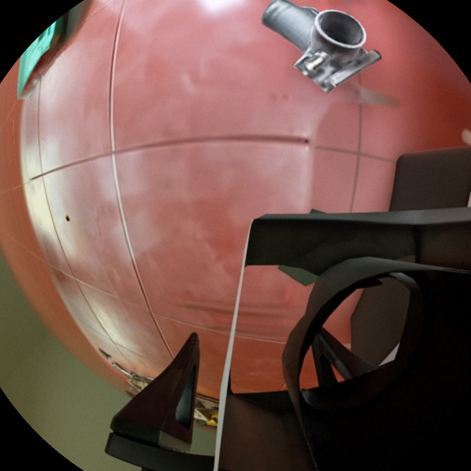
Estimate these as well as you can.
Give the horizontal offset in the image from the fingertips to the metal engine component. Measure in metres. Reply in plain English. Close to 0.050 m right.
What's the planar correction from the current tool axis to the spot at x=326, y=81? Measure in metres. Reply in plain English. It's 0.053 m right and 0.165 m up.
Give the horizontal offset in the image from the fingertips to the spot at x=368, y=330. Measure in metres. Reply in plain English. Close to 0.133 m right.
